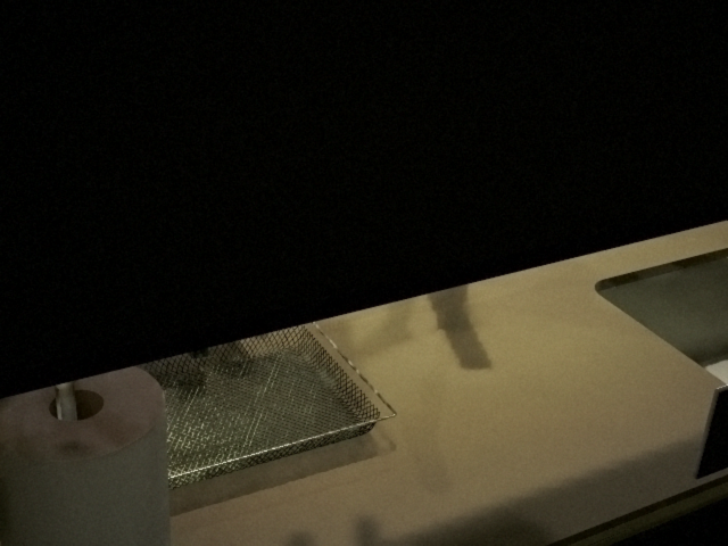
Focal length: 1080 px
- Which one is less deep in the scene, the frying basket at pixel 377,419 or the surface at 148,481?
- The surface at 148,481 is nearer.
- Which one is less deep in the scene, the surface at 670,211 or the surface at 374,79?
- The surface at 374,79 is nearer.
- Which one is less deep in the scene, the surface at 644,72 or the surface at 322,403?
- The surface at 644,72 is nearer.
- Which one is less deep in the scene, the surface at 625,404 or the surface at 435,225?
- The surface at 435,225 is nearer.
- Let me check the distance from the surface at 625,404 to the frying basket at pixel 377,419.
- Somewhere around 13.6 inches.
- The surface at 435,225 to the surface at 322,403, how far?
- Around 26.5 inches, point to point.
